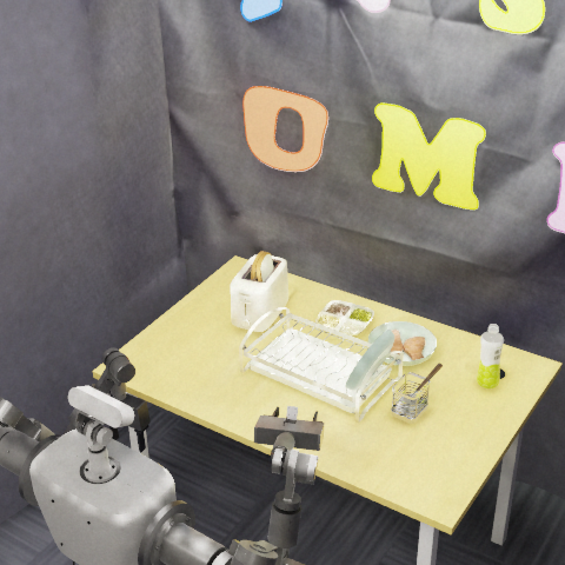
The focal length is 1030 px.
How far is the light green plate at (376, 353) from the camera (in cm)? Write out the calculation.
Actual size: about 20.4 cm
Edge pixels: (346, 388), (392, 333)
Apparent size = sqrt((392 - 346)^2 + (388 - 333)^2) = 72 px
Distance from the camera = focal length * actual size / apparent size = 1030 * 20.4 / 72 = 291.8 cm
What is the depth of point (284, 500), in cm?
241.2
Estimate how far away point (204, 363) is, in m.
3.21
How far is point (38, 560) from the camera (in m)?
3.55
